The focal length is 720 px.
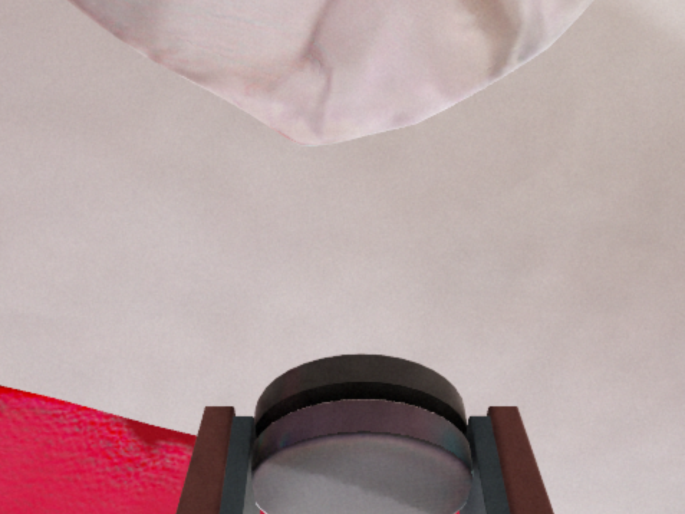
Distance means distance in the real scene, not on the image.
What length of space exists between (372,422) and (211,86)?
337 mm

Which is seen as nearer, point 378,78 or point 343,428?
point 343,428

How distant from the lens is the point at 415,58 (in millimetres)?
413

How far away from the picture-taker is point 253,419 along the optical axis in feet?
0.35

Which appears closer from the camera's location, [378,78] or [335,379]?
[335,379]

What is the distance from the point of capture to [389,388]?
0.10 metres

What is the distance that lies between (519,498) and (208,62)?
1.116 feet

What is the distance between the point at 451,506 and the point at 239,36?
339 mm

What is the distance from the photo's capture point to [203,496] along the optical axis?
0.10 metres

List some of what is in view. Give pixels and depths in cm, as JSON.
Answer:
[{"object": "grey disc", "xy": [378, 428], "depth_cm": 9.5}]

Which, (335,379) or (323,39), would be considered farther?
(323,39)

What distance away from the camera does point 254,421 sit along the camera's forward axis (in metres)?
0.11

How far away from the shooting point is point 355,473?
0.336 ft

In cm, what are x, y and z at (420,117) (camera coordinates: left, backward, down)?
(-4.4, -41.5, -8.0)

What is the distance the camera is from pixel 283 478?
10.3 cm

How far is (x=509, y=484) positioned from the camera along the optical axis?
0.316 ft

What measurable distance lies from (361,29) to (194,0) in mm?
98

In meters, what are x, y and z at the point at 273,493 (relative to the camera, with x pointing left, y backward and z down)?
(0.010, -0.106, 0.035)
